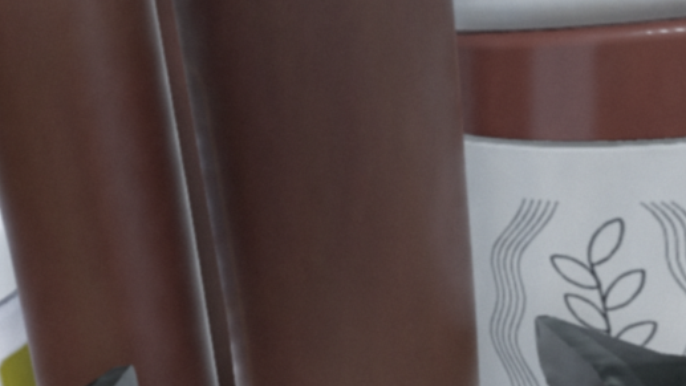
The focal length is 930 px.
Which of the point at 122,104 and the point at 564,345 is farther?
the point at 122,104

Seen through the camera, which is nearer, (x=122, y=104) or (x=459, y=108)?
(x=459, y=108)

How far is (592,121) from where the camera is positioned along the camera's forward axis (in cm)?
14.6

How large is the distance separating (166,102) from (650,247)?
0.087 meters

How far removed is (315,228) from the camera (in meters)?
0.107

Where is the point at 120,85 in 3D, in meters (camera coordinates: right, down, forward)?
(-0.038, -0.018, 0.158)

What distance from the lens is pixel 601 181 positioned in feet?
0.487

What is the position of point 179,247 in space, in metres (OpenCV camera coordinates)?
(-0.030, 0.010, 0.170)

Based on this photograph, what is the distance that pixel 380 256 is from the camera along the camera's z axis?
10.9cm

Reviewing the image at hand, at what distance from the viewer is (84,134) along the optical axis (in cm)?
15.6

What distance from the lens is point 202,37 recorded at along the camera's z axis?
10.7 cm

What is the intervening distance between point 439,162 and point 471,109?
0.052m

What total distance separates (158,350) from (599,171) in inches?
3.26

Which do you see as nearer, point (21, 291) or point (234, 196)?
point (234, 196)

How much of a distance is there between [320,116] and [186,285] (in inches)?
3.07

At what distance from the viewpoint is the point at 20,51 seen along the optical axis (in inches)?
6.01

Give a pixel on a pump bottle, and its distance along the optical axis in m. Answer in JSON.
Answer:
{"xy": [283, 73], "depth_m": 0.103}

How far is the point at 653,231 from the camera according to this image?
14.7 cm
